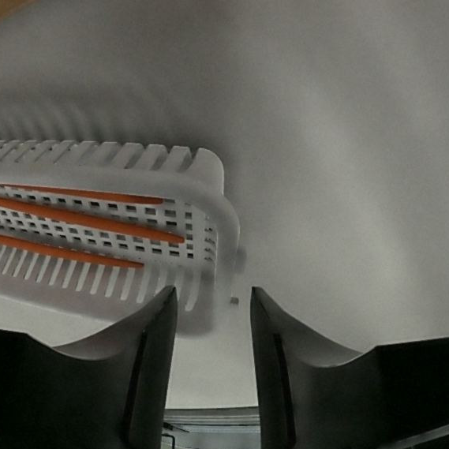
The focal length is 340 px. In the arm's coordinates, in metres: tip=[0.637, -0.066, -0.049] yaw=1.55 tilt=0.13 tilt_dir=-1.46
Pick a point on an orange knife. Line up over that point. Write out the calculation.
Orange knife: pixel (69, 217)
Where the gripper would land: (215, 271)
Error right in the picture ≈ -0.077 m
Error up in the picture ≈ 0.004 m
Picture right, in the arm's axes = (cos(yaw), sin(yaw)) = (cos(1.55), sin(1.55)) = (0.021, 1.000)
Picture up, in the arm's axes = (-sin(yaw), cos(yaw)) = (-1.000, 0.021)
Move = error right · picture right + error up · picture up = -0.077 · (0.021, 1.000) + 0.004 · (-1.000, 0.021) = (-0.006, -0.077) m
Goal = tip + move = (0.637, -0.066) + (-0.006, -0.077) = (0.631, -0.143) m
Length of the move = √((-0.006)² + (-0.077)²) = 0.077 m
Lined up before the move (within 0.02 m)? 0.077 ≥ 0.02, so no
